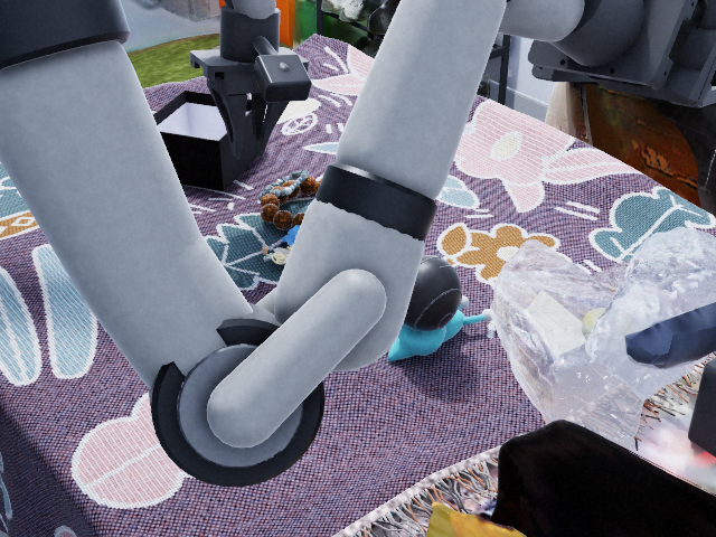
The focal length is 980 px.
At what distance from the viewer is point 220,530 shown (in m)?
0.68

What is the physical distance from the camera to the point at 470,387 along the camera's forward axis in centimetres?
80.7

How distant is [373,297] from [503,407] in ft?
1.09

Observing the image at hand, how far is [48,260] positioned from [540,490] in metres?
0.56

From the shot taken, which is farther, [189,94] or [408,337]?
[189,94]

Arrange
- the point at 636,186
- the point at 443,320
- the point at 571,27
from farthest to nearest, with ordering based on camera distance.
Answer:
the point at 636,186, the point at 443,320, the point at 571,27

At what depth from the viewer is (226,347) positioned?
0.48 meters

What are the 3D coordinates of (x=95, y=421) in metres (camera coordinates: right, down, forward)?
(-0.207, 0.120, 0.773)

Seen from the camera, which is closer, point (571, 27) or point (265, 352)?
point (265, 352)

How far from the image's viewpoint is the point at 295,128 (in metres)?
1.23

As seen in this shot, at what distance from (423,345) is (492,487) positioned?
15.7 cm

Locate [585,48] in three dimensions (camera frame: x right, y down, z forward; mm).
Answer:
(140, -135, 604)

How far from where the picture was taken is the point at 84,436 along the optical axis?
2.489ft

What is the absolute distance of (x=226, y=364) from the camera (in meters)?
0.49

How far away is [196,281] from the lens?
484 millimetres

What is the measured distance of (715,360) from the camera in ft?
2.34

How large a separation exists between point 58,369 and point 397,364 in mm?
286
